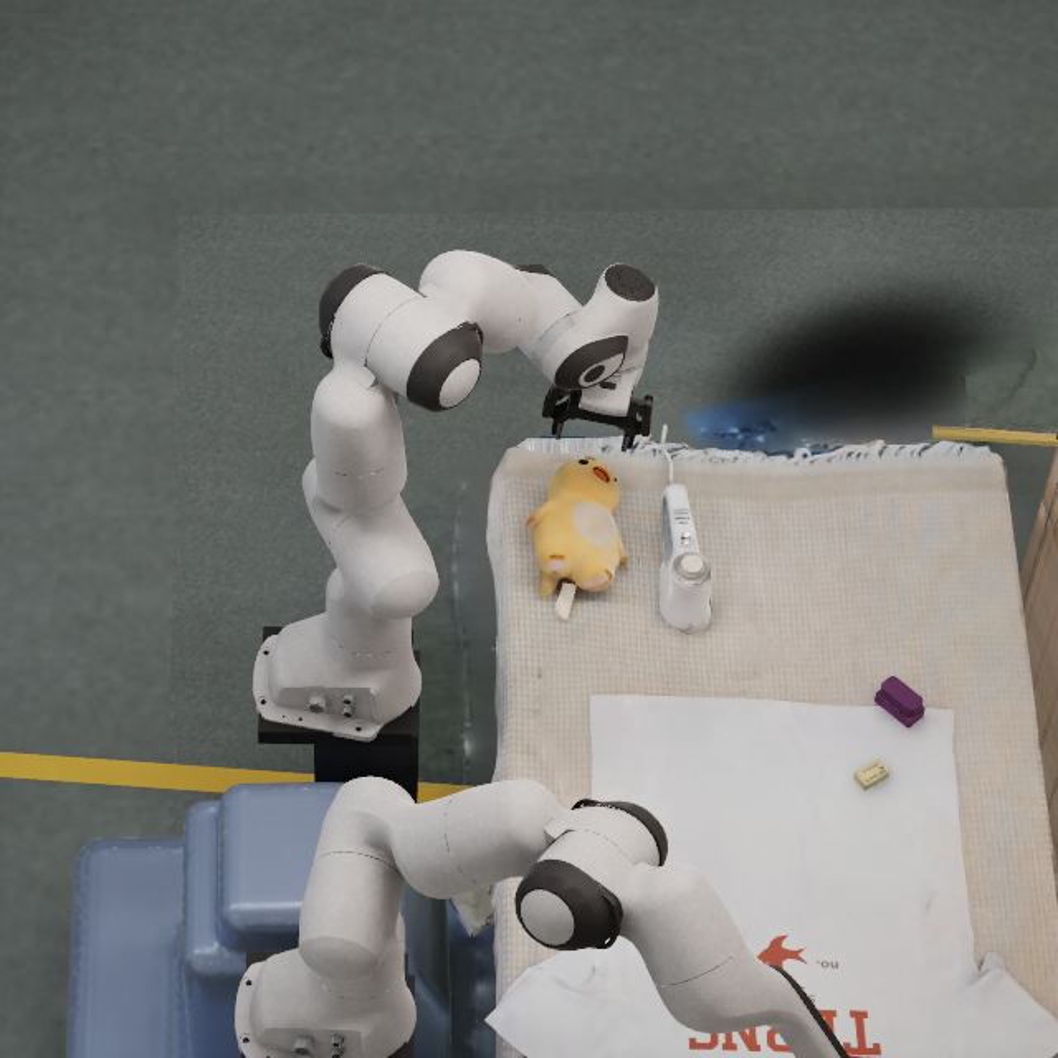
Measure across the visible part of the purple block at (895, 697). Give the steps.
True span ≈ 6.8 cm
Edge pixels: (881, 685), (920, 717)
Apparent span = √((920 − 881)² + (717 − 685)²) = 50 px
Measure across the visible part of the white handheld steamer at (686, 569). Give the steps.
True span ≈ 20.4 cm
Edge pixels: (686, 488), (686, 633)
Apparent span = 633 − 488 = 145 px
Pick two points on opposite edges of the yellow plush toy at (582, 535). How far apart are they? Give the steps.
True span ≈ 11.9 cm
Edge pixels: (534, 545), (618, 529)
Apparent span = √((618 − 534)² + (545 − 529)²) = 86 px
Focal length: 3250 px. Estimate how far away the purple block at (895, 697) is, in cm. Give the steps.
Distance from the camera = focal length × true span ÷ apparent span = 3250 × 6.8 ÷ 50 = 442.0 cm
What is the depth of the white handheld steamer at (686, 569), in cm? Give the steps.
Distance from the camera = focal length × true span ÷ apparent span = 3250 × 20.4 ÷ 145 = 457.2 cm
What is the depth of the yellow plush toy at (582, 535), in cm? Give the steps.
Distance from the camera = focal length × true span ÷ apparent span = 3250 × 11.9 ÷ 86 = 449.7 cm
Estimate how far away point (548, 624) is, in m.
4.440
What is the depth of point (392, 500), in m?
3.963
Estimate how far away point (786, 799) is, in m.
4.282
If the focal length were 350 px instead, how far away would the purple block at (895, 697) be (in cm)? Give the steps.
Distance from the camera = focal length × true span ÷ apparent span = 350 × 6.8 ÷ 50 = 47.6 cm
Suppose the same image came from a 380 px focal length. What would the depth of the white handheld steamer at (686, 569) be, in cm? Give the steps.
Distance from the camera = focal length × true span ÷ apparent span = 380 × 20.4 ÷ 145 = 53.5 cm
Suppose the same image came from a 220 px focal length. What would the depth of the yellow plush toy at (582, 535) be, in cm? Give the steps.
Distance from the camera = focal length × true span ÷ apparent span = 220 × 11.9 ÷ 86 = 30.4 cm
